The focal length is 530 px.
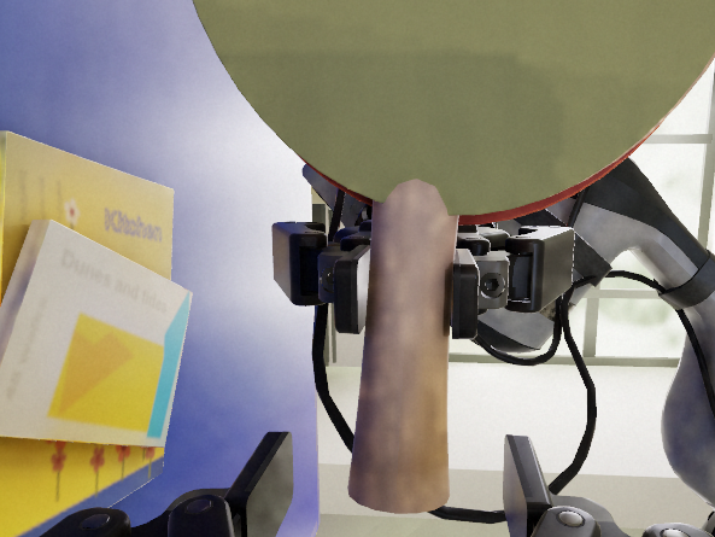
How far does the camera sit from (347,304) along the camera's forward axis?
0.491 feet

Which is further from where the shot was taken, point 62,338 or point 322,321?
point 62,338

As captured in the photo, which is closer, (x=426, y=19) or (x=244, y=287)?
(x=426, y=19)

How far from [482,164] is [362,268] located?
0.150 feet

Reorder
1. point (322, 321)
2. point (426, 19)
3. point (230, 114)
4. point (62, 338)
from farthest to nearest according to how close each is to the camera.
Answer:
point (230, 114)
point (62, 338)
point (322, 321)
point (426, 19)

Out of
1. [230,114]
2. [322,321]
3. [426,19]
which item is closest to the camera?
[426,19]

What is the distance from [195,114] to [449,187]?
533mm

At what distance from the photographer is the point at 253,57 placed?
144 millimetres

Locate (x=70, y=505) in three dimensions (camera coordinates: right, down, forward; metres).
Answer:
(-0.198, 0.165, 0.392)

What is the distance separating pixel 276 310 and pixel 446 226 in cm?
77.8

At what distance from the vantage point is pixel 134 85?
1.633ft

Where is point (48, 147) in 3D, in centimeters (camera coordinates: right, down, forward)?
(-20.1, -7.9, 37.2)

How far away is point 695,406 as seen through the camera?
0.40 m

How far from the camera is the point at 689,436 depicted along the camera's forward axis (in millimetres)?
398

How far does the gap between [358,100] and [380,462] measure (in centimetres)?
10.3

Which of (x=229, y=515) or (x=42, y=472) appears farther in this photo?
(x=42, y=472)

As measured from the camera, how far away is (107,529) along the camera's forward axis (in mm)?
108

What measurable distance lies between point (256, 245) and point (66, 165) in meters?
0.42

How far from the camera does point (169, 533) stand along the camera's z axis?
107mm

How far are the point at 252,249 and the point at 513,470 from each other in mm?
689

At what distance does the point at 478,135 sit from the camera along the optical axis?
0.14 metres

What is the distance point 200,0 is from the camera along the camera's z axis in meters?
0.14

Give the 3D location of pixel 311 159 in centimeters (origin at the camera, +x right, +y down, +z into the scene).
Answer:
(-1.2, -3.0, 14.7)
